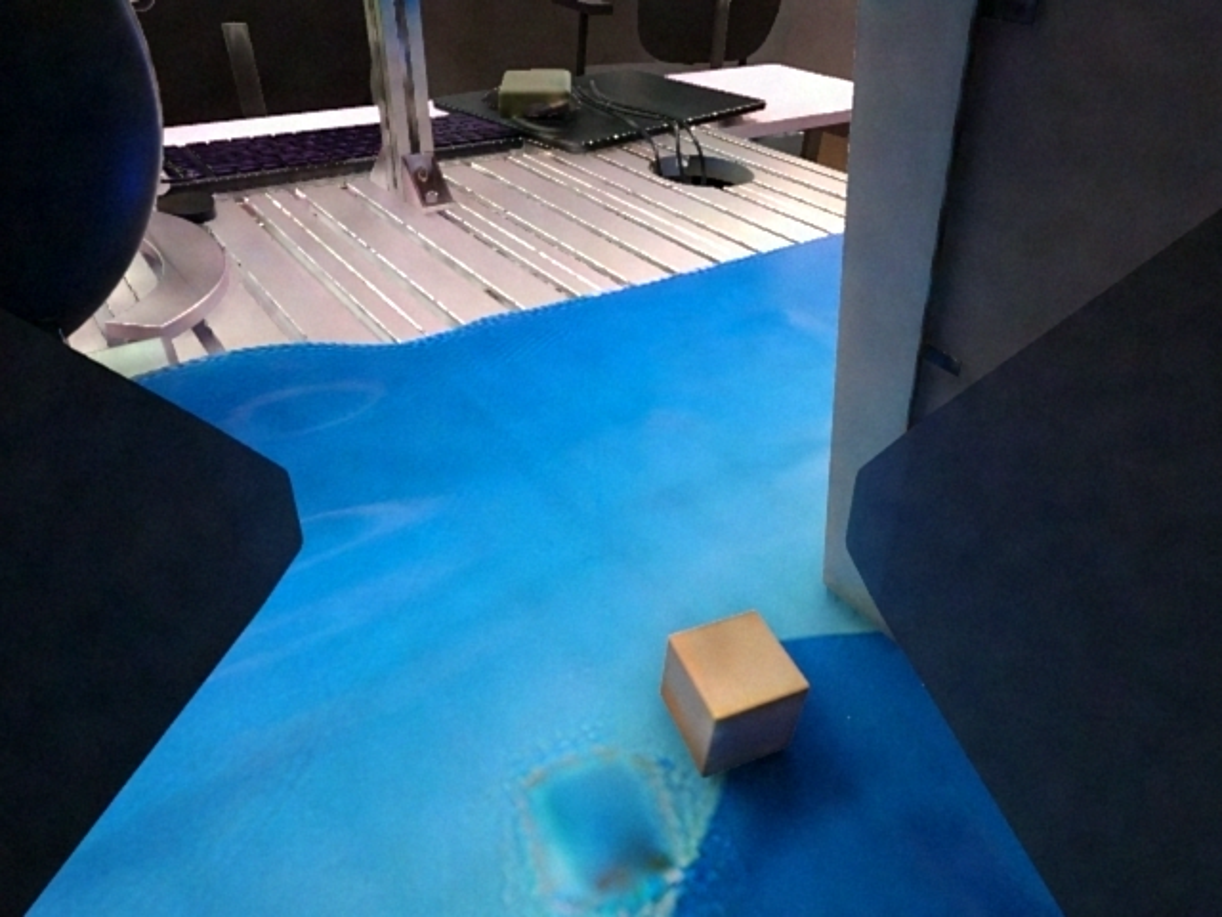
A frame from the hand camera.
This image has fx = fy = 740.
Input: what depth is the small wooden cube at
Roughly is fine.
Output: 8 inches.
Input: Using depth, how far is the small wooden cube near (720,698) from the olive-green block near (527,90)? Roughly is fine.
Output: 28 inches.
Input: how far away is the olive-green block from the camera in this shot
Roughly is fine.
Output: 30 inches.
